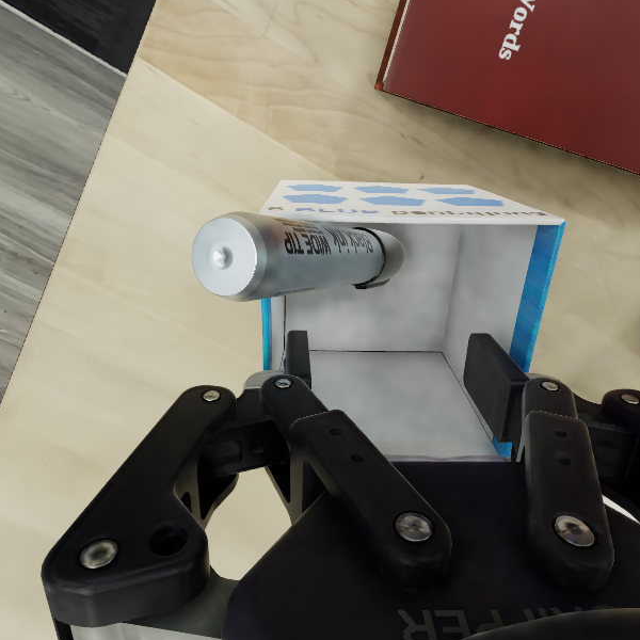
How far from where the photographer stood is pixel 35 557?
14.42 inches

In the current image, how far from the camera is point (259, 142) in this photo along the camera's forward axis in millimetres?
256

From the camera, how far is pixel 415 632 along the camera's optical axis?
65 millimetres

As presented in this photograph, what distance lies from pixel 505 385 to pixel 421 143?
0.563ft

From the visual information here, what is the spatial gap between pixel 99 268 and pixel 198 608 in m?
0.249

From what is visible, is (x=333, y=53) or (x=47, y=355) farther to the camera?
(x=47, y=355)

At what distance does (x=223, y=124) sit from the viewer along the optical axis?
0.828 feet

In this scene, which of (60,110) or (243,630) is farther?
(60,110)

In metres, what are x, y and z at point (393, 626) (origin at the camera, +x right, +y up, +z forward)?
(0.010, -0.043, 0.065)

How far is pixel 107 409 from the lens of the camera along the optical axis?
1.043 ft

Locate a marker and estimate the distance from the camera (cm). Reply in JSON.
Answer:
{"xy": [328, 252], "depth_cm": 12.9}

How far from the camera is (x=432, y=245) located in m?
0.229

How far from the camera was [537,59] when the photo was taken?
212 millimetres

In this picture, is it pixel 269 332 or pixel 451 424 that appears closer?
pixel 269 332

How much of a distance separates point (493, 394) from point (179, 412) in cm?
9.5

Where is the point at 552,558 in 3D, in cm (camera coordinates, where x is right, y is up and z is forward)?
(3.5, -3.6, 7.0)

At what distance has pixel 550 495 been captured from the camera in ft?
0.263

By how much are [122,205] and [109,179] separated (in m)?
0.015
